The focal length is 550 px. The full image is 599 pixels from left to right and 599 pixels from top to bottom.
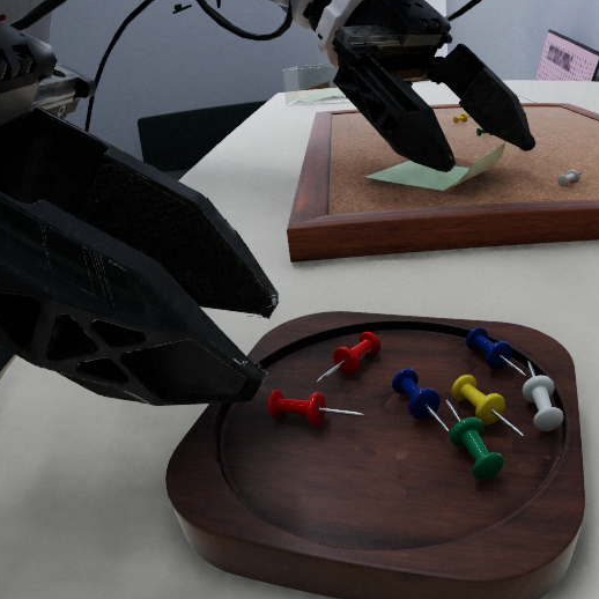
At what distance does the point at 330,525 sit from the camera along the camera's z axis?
0.331 ft

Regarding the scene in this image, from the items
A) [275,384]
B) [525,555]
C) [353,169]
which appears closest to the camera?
[525,555]

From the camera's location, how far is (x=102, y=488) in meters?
0.133

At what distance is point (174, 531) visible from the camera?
118 millimetres

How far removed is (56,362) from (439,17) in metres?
0.269

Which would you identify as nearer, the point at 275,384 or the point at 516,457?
the point at 516,457

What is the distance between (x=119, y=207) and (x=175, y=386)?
0.046 m

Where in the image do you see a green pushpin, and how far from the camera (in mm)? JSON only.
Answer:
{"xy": [465, 431], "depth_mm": 110}

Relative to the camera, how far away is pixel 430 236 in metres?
0.238

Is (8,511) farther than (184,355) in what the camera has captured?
Yes

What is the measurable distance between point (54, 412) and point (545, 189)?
0.824 feet

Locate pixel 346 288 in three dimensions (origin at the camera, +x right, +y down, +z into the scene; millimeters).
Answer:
(19, -4, 219)

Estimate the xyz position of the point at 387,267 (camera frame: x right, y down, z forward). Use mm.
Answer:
(38, -14, 232)

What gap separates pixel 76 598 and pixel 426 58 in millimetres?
311

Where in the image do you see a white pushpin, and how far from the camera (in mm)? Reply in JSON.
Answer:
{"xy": [549, 419], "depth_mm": 111}

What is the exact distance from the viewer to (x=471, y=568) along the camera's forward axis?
0.083 m

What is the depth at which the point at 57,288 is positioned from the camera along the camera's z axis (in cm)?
8.6

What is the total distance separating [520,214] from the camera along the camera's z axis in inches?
9.08

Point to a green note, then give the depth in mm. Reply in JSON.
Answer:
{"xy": [442, 182], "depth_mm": 289}

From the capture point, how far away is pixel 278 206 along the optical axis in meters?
0.331
